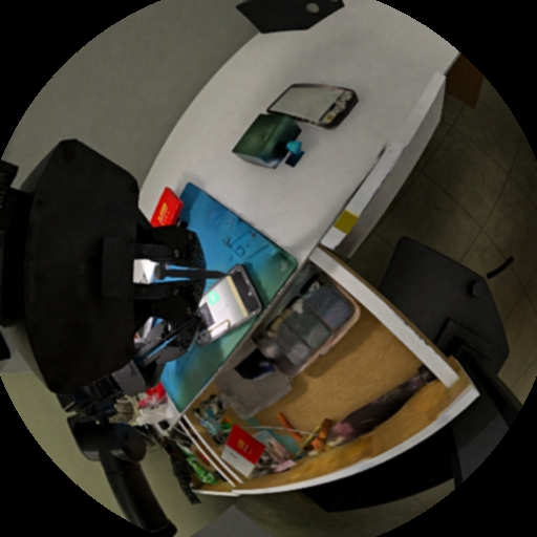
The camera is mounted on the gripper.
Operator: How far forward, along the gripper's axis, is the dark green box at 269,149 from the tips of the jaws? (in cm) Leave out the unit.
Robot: 1.3
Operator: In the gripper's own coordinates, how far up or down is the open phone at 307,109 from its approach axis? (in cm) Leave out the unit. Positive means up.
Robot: 21.6
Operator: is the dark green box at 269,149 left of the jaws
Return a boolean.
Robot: false
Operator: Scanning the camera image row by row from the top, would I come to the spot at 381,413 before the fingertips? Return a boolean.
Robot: false
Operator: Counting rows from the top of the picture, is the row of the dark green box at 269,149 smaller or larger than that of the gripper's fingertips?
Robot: smaller
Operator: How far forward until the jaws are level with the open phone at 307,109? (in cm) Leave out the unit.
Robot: 0.8
